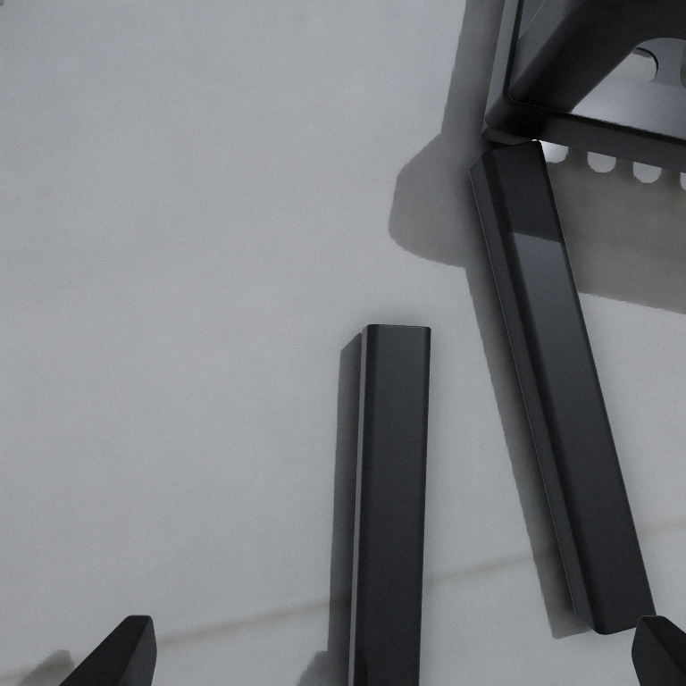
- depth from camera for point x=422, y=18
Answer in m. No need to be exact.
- approx. 0.25 m
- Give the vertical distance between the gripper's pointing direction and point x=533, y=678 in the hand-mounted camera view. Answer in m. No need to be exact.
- down 0.11 m
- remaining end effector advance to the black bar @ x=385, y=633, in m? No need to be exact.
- approx. 0.07 m
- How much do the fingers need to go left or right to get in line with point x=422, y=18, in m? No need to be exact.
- right 0.02 m
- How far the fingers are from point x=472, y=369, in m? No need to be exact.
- approx. 0.14 m
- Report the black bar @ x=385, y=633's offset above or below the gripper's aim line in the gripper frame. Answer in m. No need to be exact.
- down 0.08 m
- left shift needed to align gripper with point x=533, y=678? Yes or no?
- no
